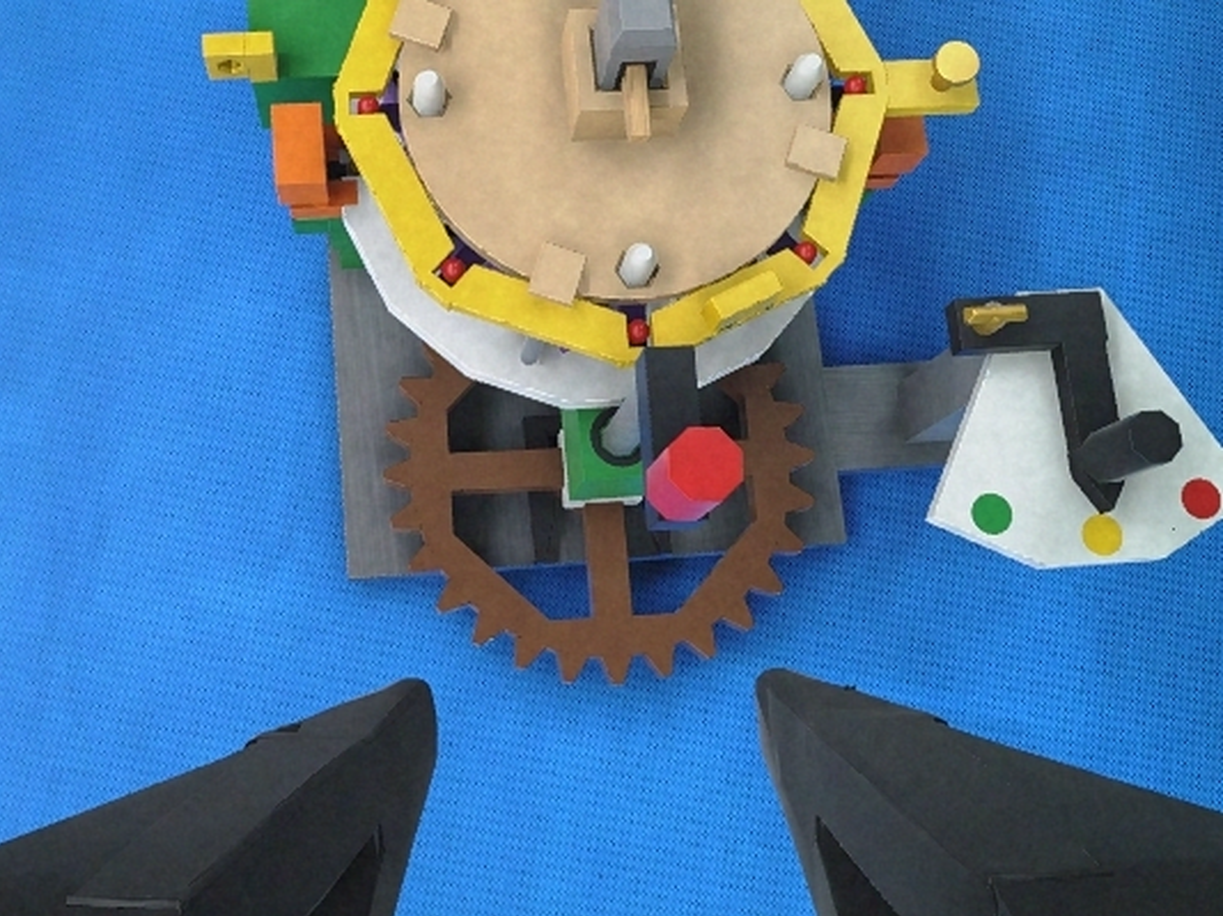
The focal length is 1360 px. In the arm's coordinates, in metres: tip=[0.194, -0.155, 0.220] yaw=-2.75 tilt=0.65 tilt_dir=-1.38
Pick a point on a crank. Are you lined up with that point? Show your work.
Crank: pixel (696, 460)
Going straight down, the gripper lands at: (469, 734)
Offset right in the picture ≈ 0.041 m
Offset up in the picture ≈ 0.054 m
Picture right, in the arm's axes = (cos(yaw), sin(yaw)) = (cos(-2.75), sin(-2.75)) = (-0.924, -0.382)
Picture up, in the arm's axes = (-sin(yaw), cos(yaw)) = (0.382, -0.924)
Move = offset right × picture right + offset up × picture up = 0.041 × (-0.924, -0.382) + 0.054 × (0.382, -0.924) = (-0.017, -0.066) m
Goal = tip + move = (0.194, -0.155) + (-0.017, -0.066) = (0.177, -0.221) m
Length of the move = √((-0.017)² + (-0.066)²) = 0.068 m
Lined up (within 0.02 m)? 0.068 ≥ 0.02, so no
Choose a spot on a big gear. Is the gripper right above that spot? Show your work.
Big gear: pixel (749, 563)
Going straight down, the gripper lands at: (469, 734)
Offset right in the picture ≈ 0.087 m
Offset up in the picture ≈ 0.049 m
Picture right, in the arm's axes = (cos(yaw), sin(yaw)) = (cos(-2.75), sin(-2.75)) = (-0.924, -0.382)
Picture up, in the arm's axes = (-sin(yaw), cos(yaw)) = (0.382, -0.924)
Move = offset right × picture right + offset up × picture up = 0.087 × (-0.924, -0.382) + 0.049 × (0.382, -0.924) = (-0.062, -0.079) m
Goal = tip + move = (0.194, -0.155) + (-0.062, -0.079) = (0.132, -0.234) m
Length of the move = √((-0.062)² + (-0.079)²) = 0.100 m
Lined up (within 0.02 m)? 0.100 ≥ 0.02, so no
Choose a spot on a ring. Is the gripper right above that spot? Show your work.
Ring: pixel (951, 92)
Going straight down, the gripper lands at: (469, 734)
Offset right in the picture ≈ 0.130 m
Offset up in the picture ≈ 0.166 m
Picture right, in the arm's axes = (cos(yaw), sin(yaw)) = (cos(-2.75), sin(-2.75)) = (-0.924, -0.382)
Picture up, in the arm's axes = (-sin(yaw), cos(yaw)) = (0.382, -0.924)
Move = offset right × picture right + offset up × picture up = 0.130 × (-0.924, -0.382) + 0.166 × (0.382, -0.924) = (-0.057, -0.203) m
Goal = tip + move = (0.194, -0.155) + (-0.057, -0.203) = (0.137, -0.358) m
Length of the move = √((-0.057)² + (-0.203)²) = 0.211 m
Lined up (within 0.02 m)? 0.211 ≥ 0.02, so no
